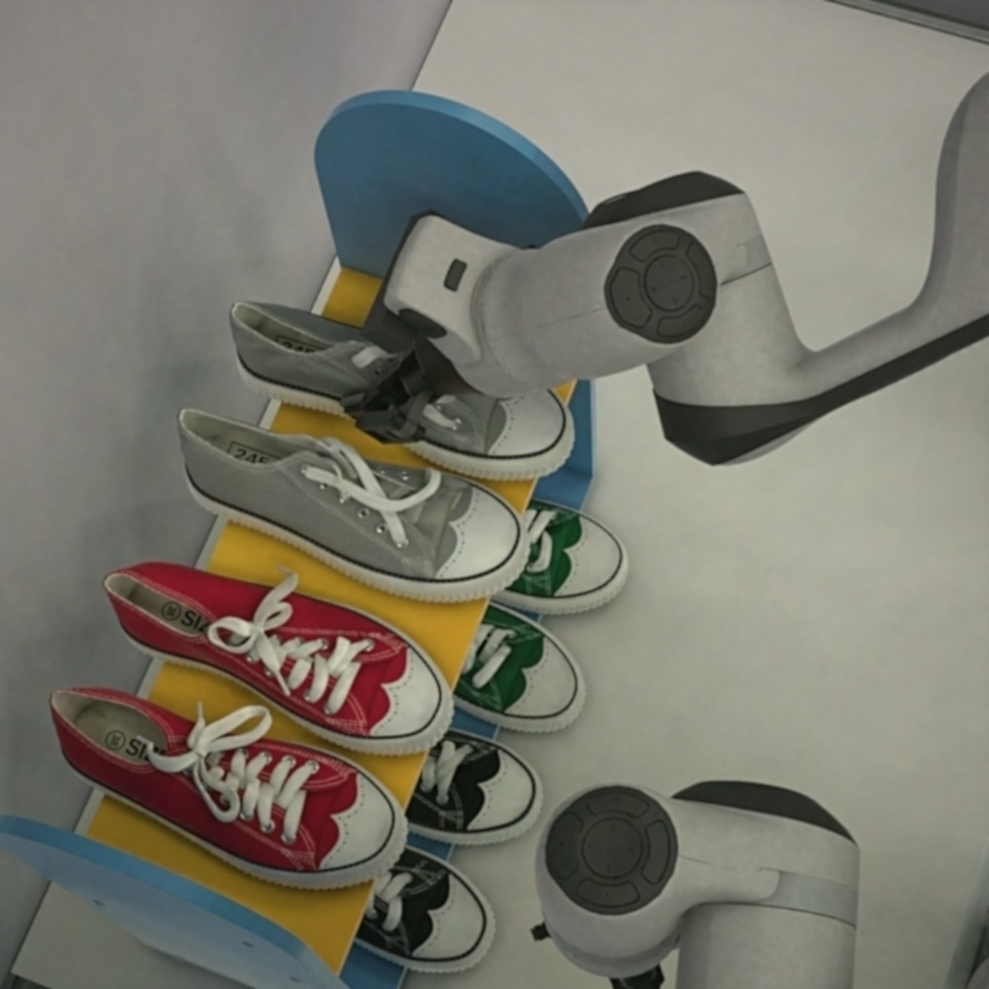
Prompt: Between the red shoe at (209, 794) and the grey shoe at (352, 531), how far is it? Answer in metres. Tell me briefly.
Response: Looks like 0.20 m.

Prompt: What's the actual width across the red shoe at (209, 794)? Answer in metres. Tell me briefly.
Response: Probably around 0.10 m.

Prompt: Give me the longest visible dimension of the red shoe at (209, 794). Answer in metres. Tell me briefly.
Response: Approximately 0.24 m.

